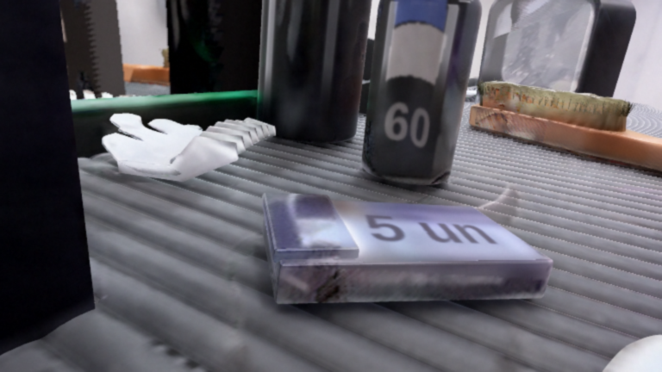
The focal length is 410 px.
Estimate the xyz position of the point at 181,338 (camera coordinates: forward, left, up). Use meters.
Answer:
(0.067, 0.024, -0.025)

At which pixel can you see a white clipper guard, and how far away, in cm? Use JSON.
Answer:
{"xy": [177, 158], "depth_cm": 12.9}

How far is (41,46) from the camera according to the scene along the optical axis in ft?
0.182

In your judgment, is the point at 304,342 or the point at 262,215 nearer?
the point at 304,342

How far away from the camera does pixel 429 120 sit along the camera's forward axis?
5.59 inches

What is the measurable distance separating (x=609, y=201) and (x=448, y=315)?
0.120 meters

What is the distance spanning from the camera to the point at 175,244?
9.6 cm

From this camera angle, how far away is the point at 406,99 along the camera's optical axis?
0.141 m

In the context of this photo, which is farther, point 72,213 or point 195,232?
point 195,232

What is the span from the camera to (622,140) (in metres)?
0.219

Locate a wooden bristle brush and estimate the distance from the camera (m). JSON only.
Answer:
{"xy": [543, 115], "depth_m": 0.256}

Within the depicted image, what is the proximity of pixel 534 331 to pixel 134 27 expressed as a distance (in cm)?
16.5

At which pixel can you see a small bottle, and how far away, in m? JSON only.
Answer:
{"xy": [427, 58], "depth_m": 0.135}

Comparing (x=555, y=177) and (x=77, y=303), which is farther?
(x=555, y=177)

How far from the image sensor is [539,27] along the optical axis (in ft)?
1.139

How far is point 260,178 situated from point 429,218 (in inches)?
2.75

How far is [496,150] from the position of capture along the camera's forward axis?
0.771ft

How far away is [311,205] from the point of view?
93mm

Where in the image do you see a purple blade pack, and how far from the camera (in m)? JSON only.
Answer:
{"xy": [369, 259], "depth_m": 0.077}

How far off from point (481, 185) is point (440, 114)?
0.130 ft

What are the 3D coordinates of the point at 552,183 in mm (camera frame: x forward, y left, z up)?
(178, -96, 1)
